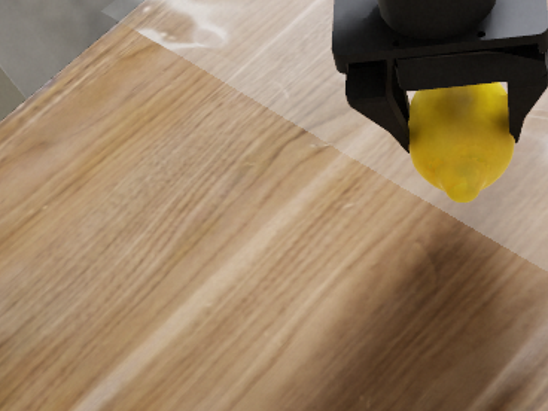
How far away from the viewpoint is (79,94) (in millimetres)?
982

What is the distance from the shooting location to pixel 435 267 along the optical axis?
82.7 cm

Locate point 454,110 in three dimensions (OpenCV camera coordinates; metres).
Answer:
(0.092, -0.048, 0.752)

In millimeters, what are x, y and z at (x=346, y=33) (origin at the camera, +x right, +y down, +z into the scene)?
(35, -82, 707)

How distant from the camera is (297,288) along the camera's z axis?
33.00 inches

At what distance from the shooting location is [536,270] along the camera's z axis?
0.81 m

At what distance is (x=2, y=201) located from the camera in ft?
3.06

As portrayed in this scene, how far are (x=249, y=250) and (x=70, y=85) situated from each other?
0.20 metres

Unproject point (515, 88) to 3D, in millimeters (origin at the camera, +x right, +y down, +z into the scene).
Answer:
(115, -56, 706)

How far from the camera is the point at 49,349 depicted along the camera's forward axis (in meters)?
0.85

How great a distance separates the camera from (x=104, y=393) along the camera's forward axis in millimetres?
818

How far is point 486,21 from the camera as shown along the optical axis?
0.69 meters

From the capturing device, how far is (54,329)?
33.68 inches

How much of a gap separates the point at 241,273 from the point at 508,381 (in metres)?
0.17
